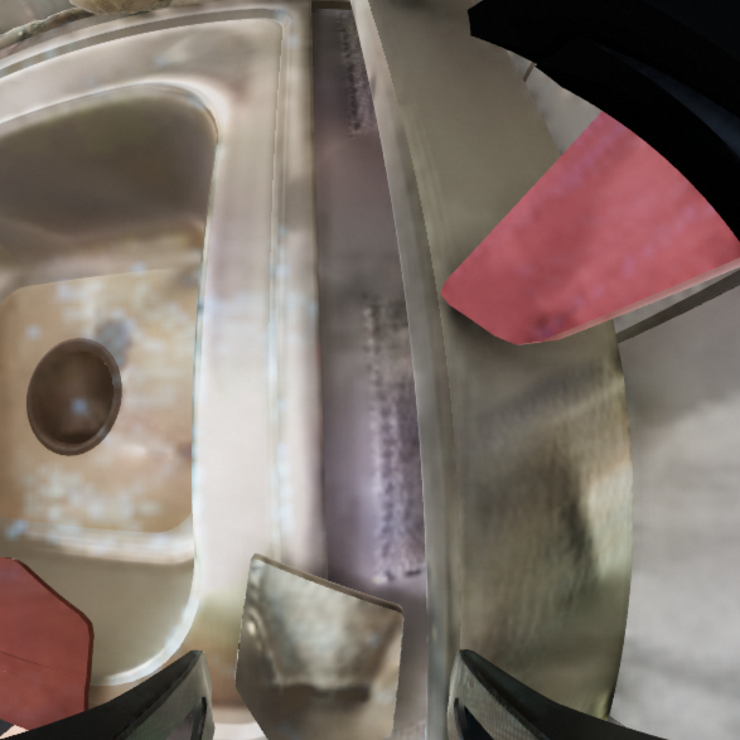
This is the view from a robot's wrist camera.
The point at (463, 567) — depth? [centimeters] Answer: 10.0 cm.
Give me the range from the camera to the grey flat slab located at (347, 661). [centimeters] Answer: The camera is 10.1 cm from the grey flat slab located at (347, 661).
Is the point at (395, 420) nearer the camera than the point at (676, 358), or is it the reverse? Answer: Going with the point at (676, 358).
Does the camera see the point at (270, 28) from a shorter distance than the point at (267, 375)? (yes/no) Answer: no
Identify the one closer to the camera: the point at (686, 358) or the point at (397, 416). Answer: The point at (686, 358) is closer.
